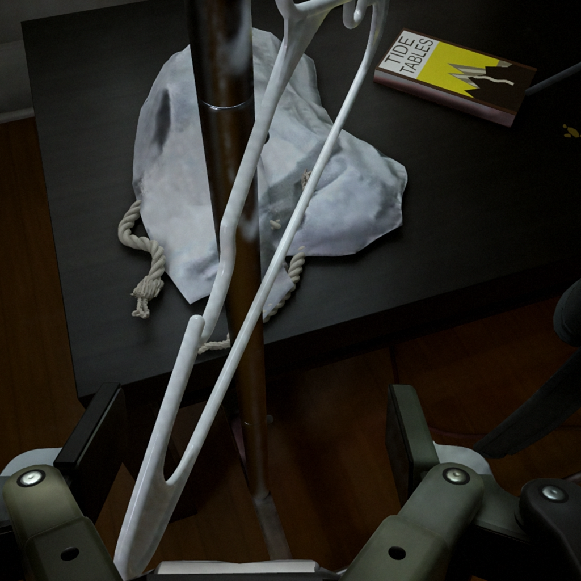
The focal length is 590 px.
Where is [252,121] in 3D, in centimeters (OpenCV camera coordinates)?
(-1.7, -7.5, 26.4)

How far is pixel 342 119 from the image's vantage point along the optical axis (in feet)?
1.292

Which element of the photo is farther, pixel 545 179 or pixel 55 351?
pixel 55 351

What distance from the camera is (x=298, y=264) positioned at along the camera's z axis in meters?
0.551

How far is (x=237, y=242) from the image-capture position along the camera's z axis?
324mm

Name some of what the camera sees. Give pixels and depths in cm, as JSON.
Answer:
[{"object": "thick twisted rope", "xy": [146, 289], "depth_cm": 52.4}, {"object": "clothes hanger", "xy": [146, 509], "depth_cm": 22.8}, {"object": "book", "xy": [430, 74], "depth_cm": 69.5}, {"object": "twisted cord", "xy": [293, 275], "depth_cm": 54.5}]

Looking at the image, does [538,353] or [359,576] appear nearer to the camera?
[359,576]

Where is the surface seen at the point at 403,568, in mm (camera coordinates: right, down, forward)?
(19, 46, 99)

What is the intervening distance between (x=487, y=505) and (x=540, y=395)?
310 mm

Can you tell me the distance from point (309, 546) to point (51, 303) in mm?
612

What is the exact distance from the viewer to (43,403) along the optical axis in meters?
0.962

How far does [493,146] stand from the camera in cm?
65.7

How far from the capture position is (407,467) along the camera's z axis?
139mm

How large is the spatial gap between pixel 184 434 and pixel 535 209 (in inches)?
24.32

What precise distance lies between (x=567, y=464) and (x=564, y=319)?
25.95 inches

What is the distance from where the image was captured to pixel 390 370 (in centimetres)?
100.4

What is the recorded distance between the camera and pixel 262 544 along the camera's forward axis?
850mm

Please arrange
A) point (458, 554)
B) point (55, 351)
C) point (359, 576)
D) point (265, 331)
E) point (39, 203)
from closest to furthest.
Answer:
point (359, 576) → point (458, 554) → point (265, 331) → point (55, 351) → point (39, 203)
